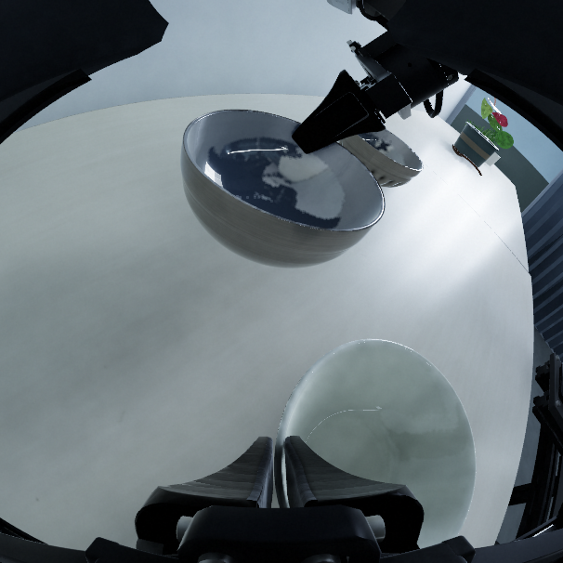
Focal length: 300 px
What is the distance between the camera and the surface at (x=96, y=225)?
It's 8.5 in away.
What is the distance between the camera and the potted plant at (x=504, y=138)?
It's 49.8 in away.
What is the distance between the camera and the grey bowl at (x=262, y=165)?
It's 9.6 in away.
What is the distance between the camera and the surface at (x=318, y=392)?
It's 6.1 in away.
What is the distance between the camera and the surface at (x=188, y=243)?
It's 9.5 in away.
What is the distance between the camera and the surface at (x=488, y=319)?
It's 14.2 in away.
